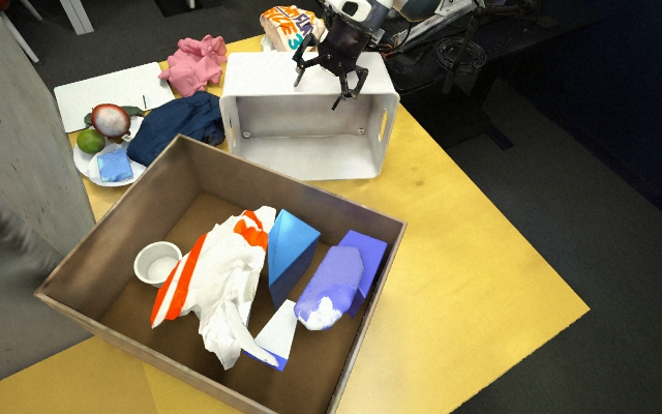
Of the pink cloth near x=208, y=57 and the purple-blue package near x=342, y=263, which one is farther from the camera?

The pink cloth is further away.

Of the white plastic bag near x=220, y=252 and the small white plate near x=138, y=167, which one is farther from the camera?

The small white plate is further away.

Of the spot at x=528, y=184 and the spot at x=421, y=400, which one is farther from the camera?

The spot at x=528, y=184 is further away.

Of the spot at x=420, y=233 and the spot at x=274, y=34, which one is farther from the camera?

The spot at x=274, y=34 is further away.

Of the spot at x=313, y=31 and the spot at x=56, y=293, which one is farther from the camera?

The spot at x=313, y=31 is further away.

